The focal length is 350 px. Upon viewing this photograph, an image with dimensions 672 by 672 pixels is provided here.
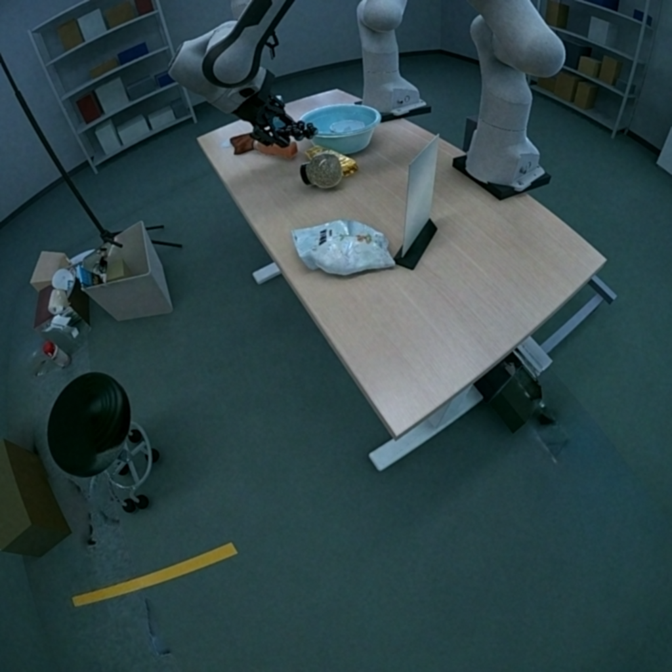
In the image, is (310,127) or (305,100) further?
(305,100)

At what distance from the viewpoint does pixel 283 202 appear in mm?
746

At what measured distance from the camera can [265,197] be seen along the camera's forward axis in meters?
0.766

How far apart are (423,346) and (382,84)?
0.867 meters

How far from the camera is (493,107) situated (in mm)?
559

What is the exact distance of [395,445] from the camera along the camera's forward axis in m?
1.122

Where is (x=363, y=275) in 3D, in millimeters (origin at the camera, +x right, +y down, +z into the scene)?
(47, -105, 600)

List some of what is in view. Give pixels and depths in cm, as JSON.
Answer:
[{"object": "round clear jar", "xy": [327, 168], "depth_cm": 69.5}, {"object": "stool", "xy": [86, 417], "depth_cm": 78.6}, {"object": "white panel", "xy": [419, 168], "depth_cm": 49.2}, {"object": "light stand", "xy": [104, 232], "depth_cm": 146.1}]

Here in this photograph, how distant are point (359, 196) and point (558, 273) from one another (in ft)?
1.475

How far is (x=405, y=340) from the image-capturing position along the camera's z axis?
20.55 inches

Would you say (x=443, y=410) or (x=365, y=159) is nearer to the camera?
(x=365, y=159)

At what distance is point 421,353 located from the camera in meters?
0.508

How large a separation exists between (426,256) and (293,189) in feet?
1.206

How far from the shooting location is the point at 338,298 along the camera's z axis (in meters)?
0.578

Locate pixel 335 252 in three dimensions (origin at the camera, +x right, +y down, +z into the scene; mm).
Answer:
(-1, -142, 579)

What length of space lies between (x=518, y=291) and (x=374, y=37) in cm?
87.8

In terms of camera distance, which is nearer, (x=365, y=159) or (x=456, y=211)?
(x=456, y=211)

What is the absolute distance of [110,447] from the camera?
74.8 cm
